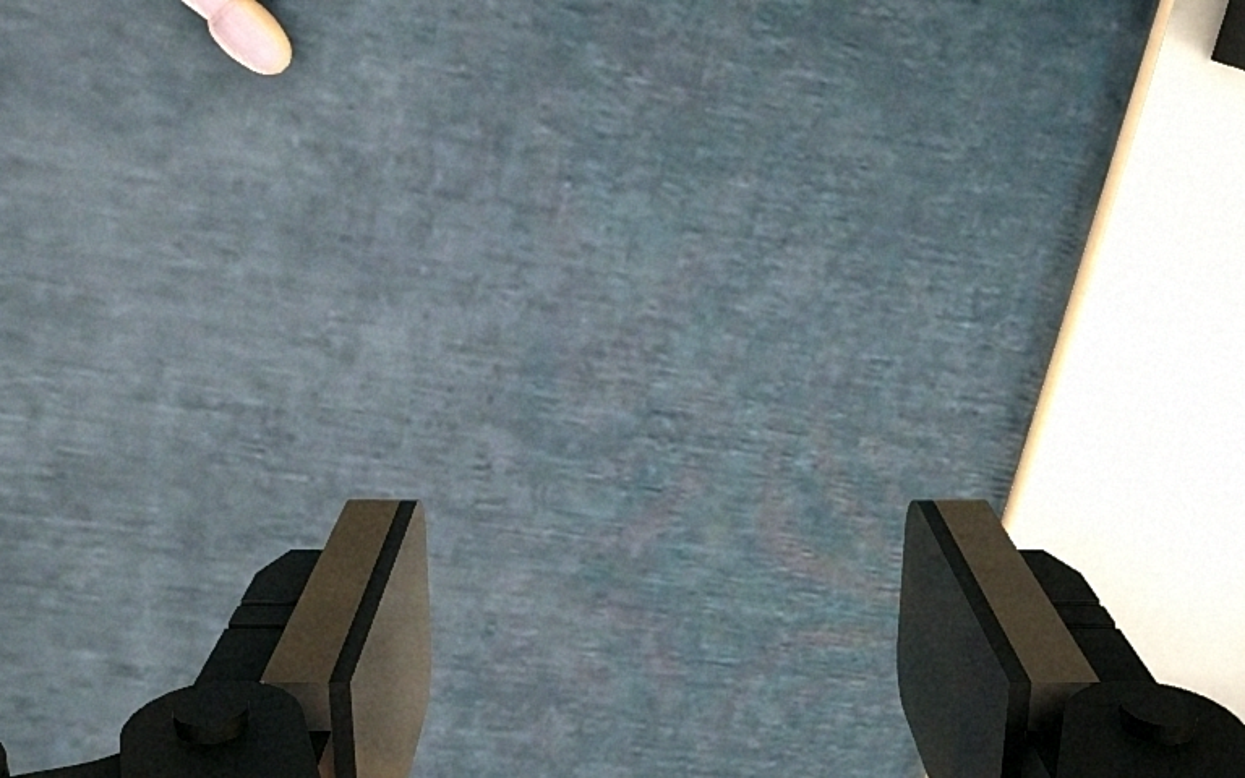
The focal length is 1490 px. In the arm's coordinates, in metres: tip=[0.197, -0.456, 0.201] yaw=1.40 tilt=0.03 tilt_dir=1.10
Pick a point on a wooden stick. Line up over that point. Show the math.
Wooden stick: at (255, 34)
Where the gripper would land: (608, 153)
Error right in the picture ≈ -0.080 m
Error up in the picture ≈ 0.031 m
Picture right, in the arm's axes = (cos(yaw), sin(yaw)) = (cos(1.40), sin(1.40)) = (0.170, 0.985)
Picture up, in the arm's axes = (-sin(yaw), cos(yaw)) = (-0.985, 0.170)
Move = error right × picture right + error up × picture up = -0.080 × (0.170, 0.985) + 0.031 × (-0.985, 0.170) = (-0.044, -0.074) m
Target = tip + move = (0.197, -0.456) + (-0.044, -0.074) = (0.153, -0.530) m
Length of the move = √((-0.044)² + (-0.074)²) = 0.086 m
Lined up before the move (within 0.02 m)? 0.086 ≥ 0.02, so no
